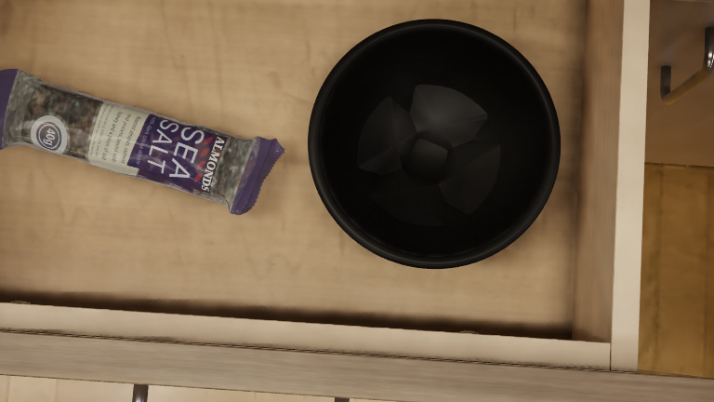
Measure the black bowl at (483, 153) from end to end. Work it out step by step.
Real span ≈ 12.3 cm
Edge pixels: (307, 143), (560, 143)
Apparent span = 560 - 307 = 253 px
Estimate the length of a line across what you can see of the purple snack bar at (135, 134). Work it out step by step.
Real span ≈ 3.7 cm
Edge pixels: (125, 175), (143, 109)
Apparent span = sqrt((143 - 125)^2 + (175 - 109)^2) = 68 px
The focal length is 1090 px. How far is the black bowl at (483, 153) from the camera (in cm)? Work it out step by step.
Depth = focal length * real span / apparent span = 1090 * 12.3 / 253 = 53.0 cm
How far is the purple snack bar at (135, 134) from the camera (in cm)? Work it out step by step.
Depth = focal length * real span / apparent span = 1090 * 3.7 / 68 = 59.3 cm
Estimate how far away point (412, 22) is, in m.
0.538
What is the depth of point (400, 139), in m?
0.579
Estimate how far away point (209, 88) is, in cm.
59.7
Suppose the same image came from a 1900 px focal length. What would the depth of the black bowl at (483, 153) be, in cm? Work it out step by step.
Depth = focal length * real span / apparent span = 1900 * 12.3 / 253 = 92.4 cm
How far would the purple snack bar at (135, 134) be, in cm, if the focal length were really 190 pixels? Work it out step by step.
Depth = focal length * real span / apparent span = 190 * 3.7 / 68 = 10.3 cm
